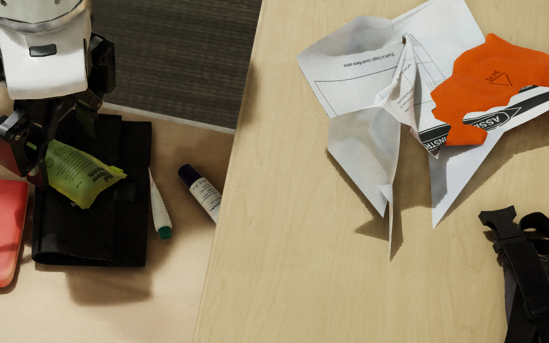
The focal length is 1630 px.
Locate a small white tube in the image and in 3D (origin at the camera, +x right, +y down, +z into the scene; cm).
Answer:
(158, 206), at (-10.6, 3.2, 149.6)

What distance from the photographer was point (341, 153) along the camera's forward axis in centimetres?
138.1

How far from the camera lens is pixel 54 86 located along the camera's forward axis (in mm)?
1298

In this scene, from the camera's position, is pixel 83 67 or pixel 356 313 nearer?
pixel 83 67

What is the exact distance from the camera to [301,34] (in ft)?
5.104

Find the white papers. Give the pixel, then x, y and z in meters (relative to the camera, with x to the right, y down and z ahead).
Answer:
[347,79], at (0.065, -0.082, 1.455)

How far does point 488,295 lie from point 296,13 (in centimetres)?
34.6

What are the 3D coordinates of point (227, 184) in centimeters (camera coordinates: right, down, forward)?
(-4.2, 1.2, 145.1)

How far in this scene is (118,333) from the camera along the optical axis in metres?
1.439

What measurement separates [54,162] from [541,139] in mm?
448

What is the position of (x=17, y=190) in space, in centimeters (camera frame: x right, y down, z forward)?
(-23.4, 1.7, 149.1)

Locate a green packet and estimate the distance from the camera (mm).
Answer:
(60,162), 1496 mm

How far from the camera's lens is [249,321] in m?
1.374

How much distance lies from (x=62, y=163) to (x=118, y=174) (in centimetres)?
5.3

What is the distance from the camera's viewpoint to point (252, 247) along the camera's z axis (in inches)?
55.74

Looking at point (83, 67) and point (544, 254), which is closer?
point (83, 67)

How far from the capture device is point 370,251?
1.423 metres

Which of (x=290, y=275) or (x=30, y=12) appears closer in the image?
(x=30, y=12)

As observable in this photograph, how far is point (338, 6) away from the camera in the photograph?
5.179 ft

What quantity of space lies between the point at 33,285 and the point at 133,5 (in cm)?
114.6
